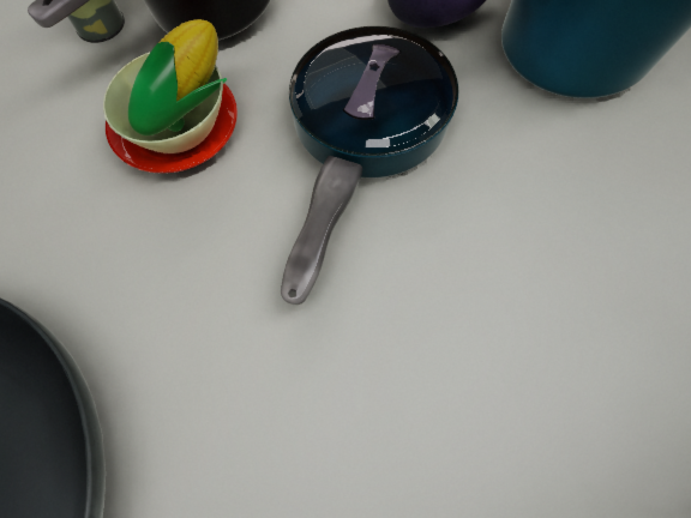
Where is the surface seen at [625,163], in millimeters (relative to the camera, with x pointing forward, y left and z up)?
(298, -184, 63)

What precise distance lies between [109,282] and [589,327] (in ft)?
0.967

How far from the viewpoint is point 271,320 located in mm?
254

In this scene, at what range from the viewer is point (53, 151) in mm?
301

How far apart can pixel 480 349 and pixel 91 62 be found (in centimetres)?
37.2

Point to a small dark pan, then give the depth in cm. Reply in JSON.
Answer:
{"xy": [331, 199], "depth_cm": 25.5}

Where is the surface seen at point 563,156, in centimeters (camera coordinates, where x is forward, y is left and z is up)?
(30.0, -14.6, 7.0)

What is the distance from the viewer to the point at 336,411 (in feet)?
0.772

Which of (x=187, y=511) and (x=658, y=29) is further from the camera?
(x=658, y=29)

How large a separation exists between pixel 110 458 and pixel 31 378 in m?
0.070

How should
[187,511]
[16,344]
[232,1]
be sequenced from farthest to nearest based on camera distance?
1. [232,1]
2. [16,344]
3. [187,511]

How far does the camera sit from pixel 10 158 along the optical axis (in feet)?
0.978

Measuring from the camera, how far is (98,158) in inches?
11.75

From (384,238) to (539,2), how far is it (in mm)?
175

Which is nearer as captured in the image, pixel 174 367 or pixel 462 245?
pixel 174 367

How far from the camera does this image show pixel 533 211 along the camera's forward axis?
0.932 ft

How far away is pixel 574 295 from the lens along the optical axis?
0.263m

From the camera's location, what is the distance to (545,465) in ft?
0.748
